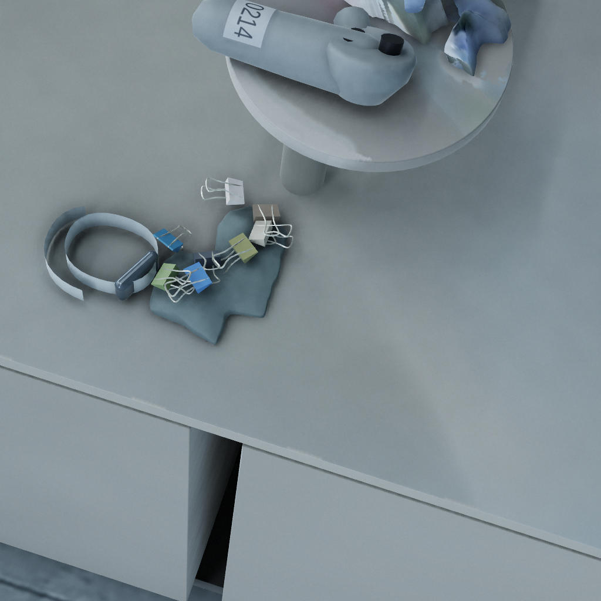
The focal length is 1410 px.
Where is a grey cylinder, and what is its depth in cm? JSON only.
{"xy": [288, 41], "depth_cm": 87.5}
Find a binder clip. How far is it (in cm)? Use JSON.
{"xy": [258, 236], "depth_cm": 98.4}
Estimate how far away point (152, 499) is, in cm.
123.7
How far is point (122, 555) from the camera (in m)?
1.477
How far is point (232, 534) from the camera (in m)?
1.261
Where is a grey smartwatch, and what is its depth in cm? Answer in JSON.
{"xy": [148, 271], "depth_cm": 97.2}
